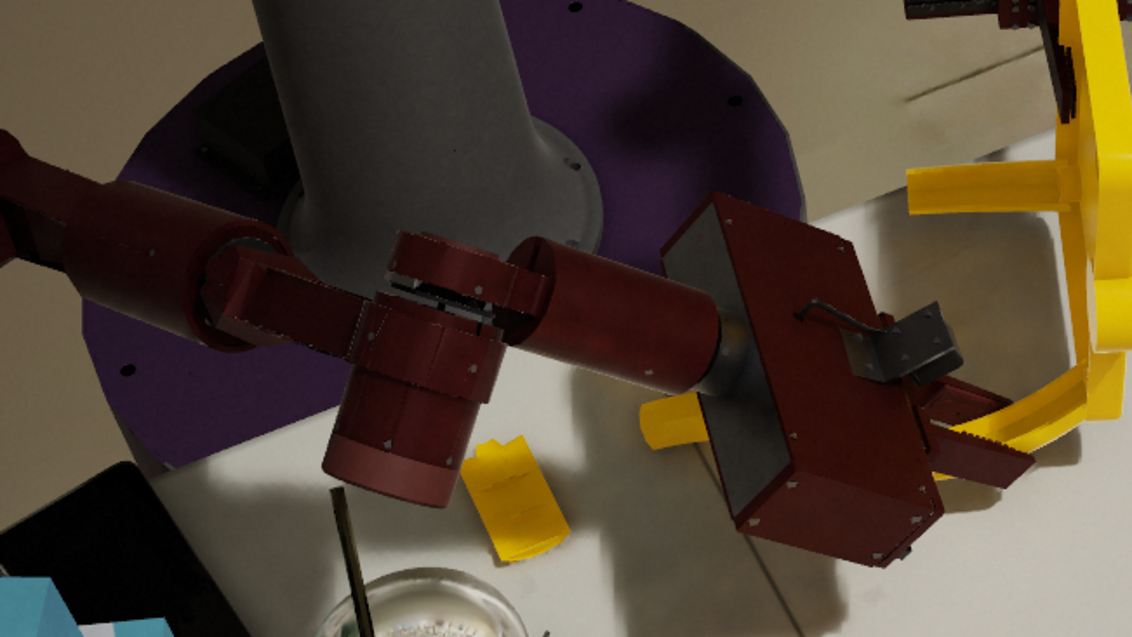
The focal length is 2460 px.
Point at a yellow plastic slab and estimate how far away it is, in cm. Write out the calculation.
Location: (517, 474)
Endpoints: (480, 513), (545, 480)
Span in pixels = sqrt((545 - 480)^2 + (513 - 480)^2) = 73 px
Physical span ≈ 3.6 cm
Depth = focal length * physical span / span in pixels = 2460 * 3.6 / 73 = 121.3 cm
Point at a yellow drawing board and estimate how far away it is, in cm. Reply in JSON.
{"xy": [1105, 103], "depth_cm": 101.2}
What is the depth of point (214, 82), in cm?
201.3
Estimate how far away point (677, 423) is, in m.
1.199
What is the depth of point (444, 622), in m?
1.037
